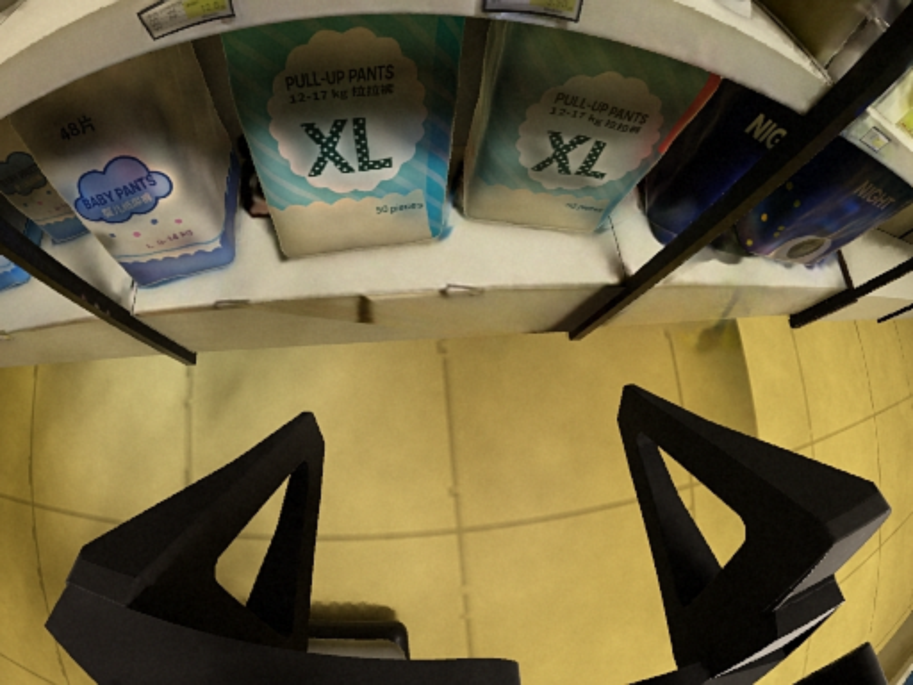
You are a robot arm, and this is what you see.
Input: 70 cm forward along the gripper axis — would that still leave it short of the surface at (320, 77)? Yes or no?
Output: No
Input: fingertips—the surface at (521, 74) distance?
Output: 40.0 cm
Input: How far ahead along the tool axis is the surface at (364, 18) from the TCP?
Output: 35.0 cm
